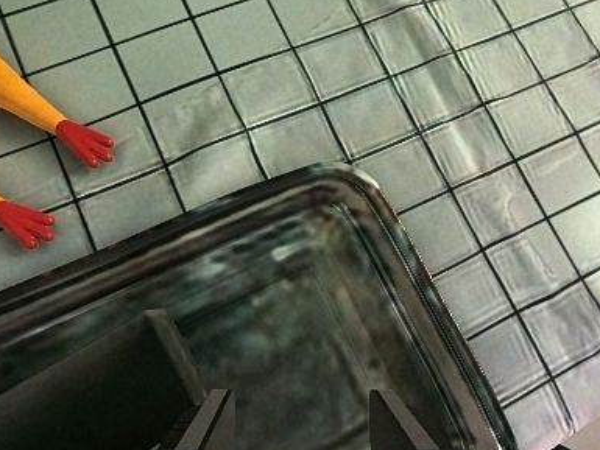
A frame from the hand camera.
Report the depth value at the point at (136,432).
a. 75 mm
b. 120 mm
b.
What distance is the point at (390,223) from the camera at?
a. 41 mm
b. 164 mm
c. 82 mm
b.
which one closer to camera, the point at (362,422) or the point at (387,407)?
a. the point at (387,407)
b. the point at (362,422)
a.
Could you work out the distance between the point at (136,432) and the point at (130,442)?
4 mm
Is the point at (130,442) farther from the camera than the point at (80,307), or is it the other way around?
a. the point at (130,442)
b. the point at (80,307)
b.
